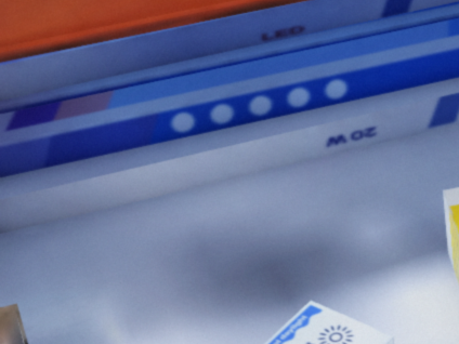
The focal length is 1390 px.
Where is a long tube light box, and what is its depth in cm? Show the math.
Position in the image: (379, 118)
Edges: (269, 119), (279, 167)
Apparent size = √((279 - 269)² + (167 - 119)²) = 49 px
Actual size ≈ 3.8 cm
Depth = focal length · actual size / apparent size = 1390 · 3.8 / 49 = 107.8 cm
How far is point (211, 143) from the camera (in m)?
1.050
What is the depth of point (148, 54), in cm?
108.2
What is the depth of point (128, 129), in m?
1.040
